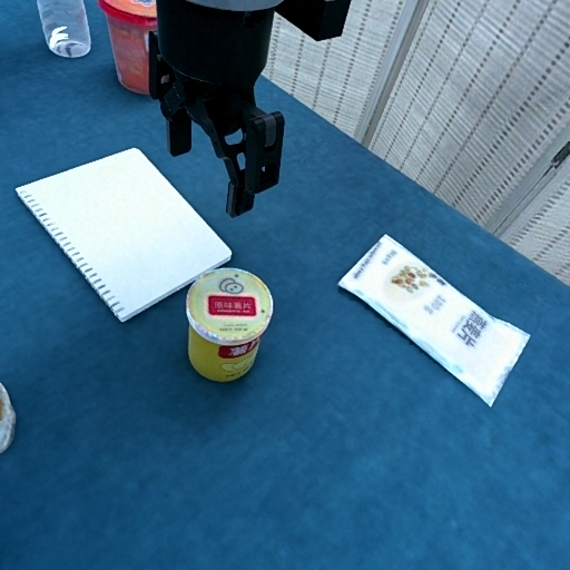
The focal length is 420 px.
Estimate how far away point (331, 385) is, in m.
0.42
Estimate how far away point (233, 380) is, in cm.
40.4
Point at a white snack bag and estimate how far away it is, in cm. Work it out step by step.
Location: (432, 304)
Opposite edges: (365, 255), (510, 371)
Size in pixels = sqrt((510 - 365)**2 + (371 - 255)**2) = 186 px
Actual size ~ 20.8 cm
Depth = focal length * actual size / size in pixels = 420 * 20.8 / 186 = 47.0 cm
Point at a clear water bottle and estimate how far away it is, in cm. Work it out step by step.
Location: (59, 38)
Opposite edges: (43, 31), (87, 22)
Size in pixels = sqrt((87 - 43)**2 + (31 - 22)**2) = 45 px
Actual size ~ 6.4 cm
Depth = focal length * actual size / size in pixels = 420 * 6.4 / 45 = 59.7 cm
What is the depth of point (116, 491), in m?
0.33
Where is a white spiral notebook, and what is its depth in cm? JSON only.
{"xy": [131, 257], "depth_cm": 45.1}
